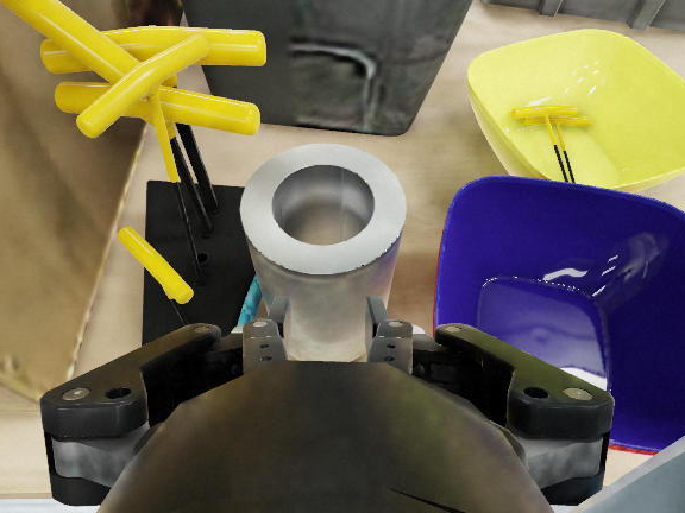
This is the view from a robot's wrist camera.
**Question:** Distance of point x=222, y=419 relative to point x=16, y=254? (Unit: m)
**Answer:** approx. 0.323 metres

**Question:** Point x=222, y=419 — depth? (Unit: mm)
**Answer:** approx. 61 millimetres

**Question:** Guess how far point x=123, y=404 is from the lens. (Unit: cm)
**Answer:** approx. 10.7 centimetres

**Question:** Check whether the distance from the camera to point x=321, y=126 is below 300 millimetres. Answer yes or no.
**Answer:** no

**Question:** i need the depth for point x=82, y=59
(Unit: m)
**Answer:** approx. 0.257 metres

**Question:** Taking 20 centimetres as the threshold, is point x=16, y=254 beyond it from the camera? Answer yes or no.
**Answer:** yes

